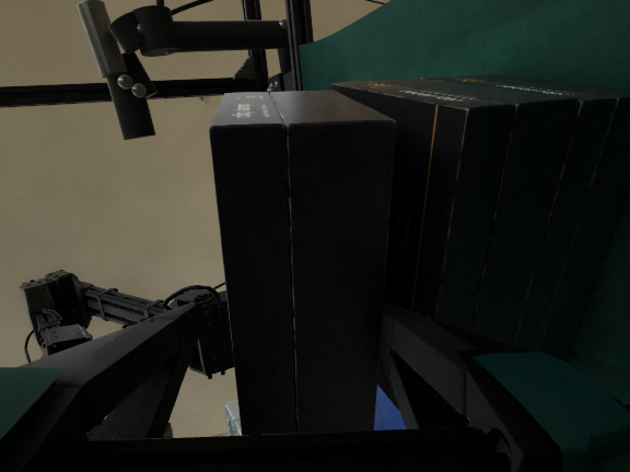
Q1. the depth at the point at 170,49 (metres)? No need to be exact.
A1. About 0.43 metres from the camera.

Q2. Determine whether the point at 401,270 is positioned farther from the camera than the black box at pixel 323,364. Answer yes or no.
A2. yes

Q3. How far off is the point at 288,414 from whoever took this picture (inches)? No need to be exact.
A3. 6 inches.

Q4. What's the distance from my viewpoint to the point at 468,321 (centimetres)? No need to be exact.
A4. 17 centimetres from the camera.

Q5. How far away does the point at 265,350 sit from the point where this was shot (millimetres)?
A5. Depth: 140 millimetres.

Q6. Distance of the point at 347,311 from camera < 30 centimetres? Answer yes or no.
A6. yes

